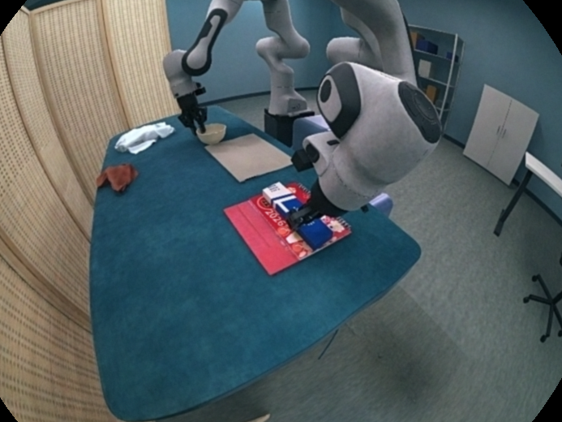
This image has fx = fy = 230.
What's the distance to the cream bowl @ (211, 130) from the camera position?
85.9 centimeters

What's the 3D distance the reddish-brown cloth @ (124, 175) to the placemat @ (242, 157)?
41.3 centimeters

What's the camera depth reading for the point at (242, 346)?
30.4 centimeters

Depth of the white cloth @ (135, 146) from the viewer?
84.2 centimeters

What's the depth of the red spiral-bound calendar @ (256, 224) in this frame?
49.9 centimeters

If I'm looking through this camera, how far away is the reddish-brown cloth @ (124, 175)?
62.5 centimeters

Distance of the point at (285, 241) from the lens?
46.0 centimeters

